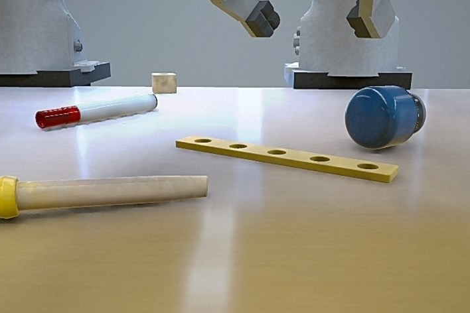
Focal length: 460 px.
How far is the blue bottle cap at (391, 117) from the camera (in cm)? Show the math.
Physical size ≈ 5.9 cm
Edge pixels: (344, 117), (425, 117)
Size in the image = 425 − 344 = 81 px
Depth = focal length × physical size / size in the image = 460 × 5.9 / 81 = 33.5 cm
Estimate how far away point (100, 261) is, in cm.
16.6
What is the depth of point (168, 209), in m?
0.215
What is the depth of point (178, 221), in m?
0.201
